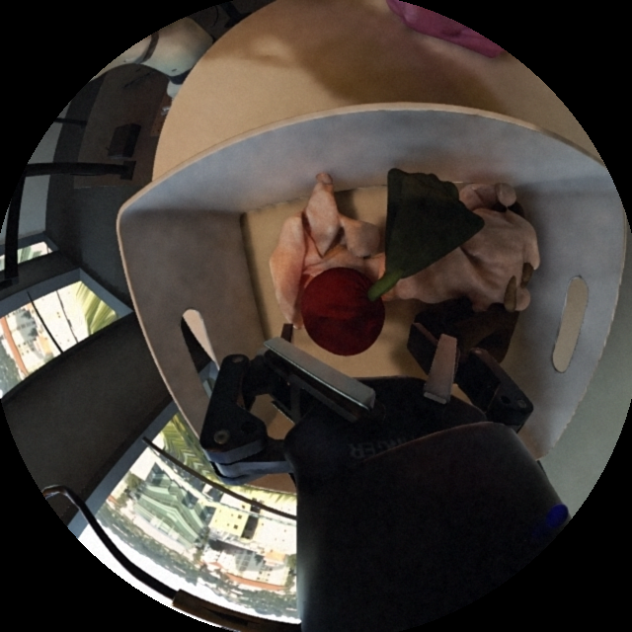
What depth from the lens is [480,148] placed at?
3.49 inches

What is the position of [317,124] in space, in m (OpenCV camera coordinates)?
(0.001, -0.087, 0.077)

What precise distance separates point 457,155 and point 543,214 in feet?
0.448

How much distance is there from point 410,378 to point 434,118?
0.126 meters

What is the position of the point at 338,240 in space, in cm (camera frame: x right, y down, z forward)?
(2.1, -7.2, 20.5)

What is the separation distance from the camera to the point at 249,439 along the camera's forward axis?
0.062 m

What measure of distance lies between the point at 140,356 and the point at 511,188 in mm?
2108

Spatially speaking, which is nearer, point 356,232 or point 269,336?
point 356,232

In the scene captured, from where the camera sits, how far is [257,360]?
0.114 meters

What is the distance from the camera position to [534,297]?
16.9cm

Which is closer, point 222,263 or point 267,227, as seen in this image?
point 222,263

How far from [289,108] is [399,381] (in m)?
0.300

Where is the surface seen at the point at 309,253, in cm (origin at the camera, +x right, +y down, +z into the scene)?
(-0.6, -5.5, 19.4)

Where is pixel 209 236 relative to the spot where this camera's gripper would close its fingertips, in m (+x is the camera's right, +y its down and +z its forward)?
(-0.134, -0.089, 0.029)

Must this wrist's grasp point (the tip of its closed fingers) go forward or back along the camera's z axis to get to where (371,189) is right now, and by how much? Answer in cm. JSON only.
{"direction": "forward", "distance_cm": 3.8}

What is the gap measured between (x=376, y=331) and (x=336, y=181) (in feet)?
0.447

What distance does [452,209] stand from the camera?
0.355ft

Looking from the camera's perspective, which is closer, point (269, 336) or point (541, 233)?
point (541, 233)

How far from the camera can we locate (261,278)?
269 millimetres

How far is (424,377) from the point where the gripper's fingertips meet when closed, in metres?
0.182

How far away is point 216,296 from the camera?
0.703 feet

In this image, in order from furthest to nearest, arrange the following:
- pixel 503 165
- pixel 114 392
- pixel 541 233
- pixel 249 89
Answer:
1. pixel 114 392
2. pixel 249 89
3. pixel 541 233
4. pixel 503 165

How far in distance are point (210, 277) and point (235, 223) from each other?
0.078 metres

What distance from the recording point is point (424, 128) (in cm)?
7.8

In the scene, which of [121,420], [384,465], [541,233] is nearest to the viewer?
[384,465]

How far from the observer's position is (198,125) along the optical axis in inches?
8.00

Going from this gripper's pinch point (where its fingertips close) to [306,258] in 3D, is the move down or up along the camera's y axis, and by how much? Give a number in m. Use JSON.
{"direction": "up", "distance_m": 0.060}
